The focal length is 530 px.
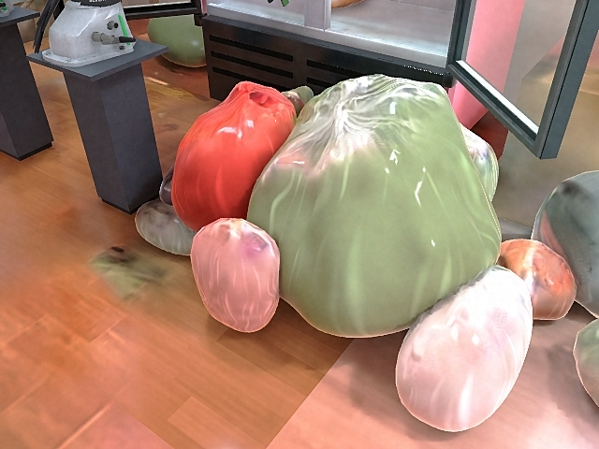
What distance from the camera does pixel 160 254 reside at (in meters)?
1.362

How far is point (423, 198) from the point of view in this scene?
95.5 cm

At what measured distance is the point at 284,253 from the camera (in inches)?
40.84

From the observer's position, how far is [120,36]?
1283mm

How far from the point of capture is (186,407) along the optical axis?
1009mm

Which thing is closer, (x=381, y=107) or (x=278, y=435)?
(x=278, y=435)

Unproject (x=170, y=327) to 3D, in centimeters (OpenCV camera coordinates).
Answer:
(-28.4, 22.8, 116.7)

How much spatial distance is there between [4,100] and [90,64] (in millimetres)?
567

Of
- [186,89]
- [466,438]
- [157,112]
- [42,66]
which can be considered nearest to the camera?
[466,438]

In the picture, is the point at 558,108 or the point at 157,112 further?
the point at 157,112

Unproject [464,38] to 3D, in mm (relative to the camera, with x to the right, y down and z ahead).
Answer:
(428, -481, 1372)

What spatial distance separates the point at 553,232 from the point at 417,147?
431mm

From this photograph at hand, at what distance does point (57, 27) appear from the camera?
4.015 feet

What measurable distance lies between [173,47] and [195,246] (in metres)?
1.496

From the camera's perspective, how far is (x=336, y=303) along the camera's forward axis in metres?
0.954

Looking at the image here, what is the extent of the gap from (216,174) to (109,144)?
1.326 ft

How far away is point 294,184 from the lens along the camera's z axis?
3.423ft
